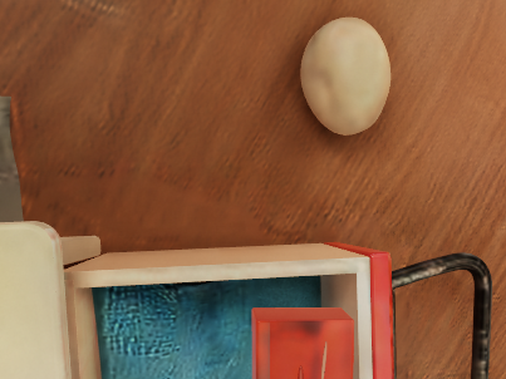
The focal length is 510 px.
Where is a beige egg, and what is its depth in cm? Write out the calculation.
Pixel: (338, 63)
Endpoints: (345, 17), (345, 135)
Span in pixels = 135 - 17 = 118 px
Actual span ~ 5.5 cm
Distance = focal length * actual span / span in pixels = 510 * 5.5 / 118 = 23.8 cm
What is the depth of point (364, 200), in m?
0.279
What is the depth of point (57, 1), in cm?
25.2
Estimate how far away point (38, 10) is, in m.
0.251
